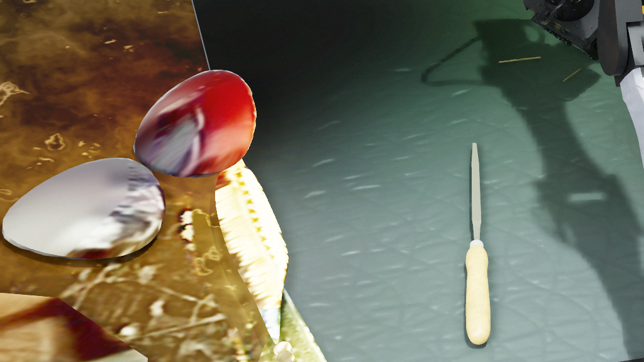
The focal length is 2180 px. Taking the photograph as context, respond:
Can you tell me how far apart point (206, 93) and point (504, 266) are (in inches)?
15.53

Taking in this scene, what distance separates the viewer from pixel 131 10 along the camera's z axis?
2.72 metres

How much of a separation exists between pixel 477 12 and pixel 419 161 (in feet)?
1.07

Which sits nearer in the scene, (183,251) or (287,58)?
(183,251)

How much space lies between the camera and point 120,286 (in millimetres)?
2316

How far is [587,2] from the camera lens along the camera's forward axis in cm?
254.9

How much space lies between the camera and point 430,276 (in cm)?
236.4

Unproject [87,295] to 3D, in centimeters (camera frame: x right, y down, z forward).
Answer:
(-24.8, 12.1, 230.1)

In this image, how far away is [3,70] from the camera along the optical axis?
2.60m

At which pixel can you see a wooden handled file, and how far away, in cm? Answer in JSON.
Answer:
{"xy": [478, 325], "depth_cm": 227.2}

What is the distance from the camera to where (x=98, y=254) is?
2.33 metres

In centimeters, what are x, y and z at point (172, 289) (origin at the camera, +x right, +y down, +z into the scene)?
(-16.0, 11.6, 232.0)

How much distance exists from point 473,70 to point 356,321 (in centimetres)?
49.3

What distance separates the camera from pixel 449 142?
2554 millimetres

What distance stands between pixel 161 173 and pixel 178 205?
0.05m

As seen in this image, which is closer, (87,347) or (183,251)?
(87,347)

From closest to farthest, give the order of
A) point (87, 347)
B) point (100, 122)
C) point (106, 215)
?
point (87, 347) < point (106, 215) < point (100, 122)

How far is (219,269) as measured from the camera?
235.1 centimetres
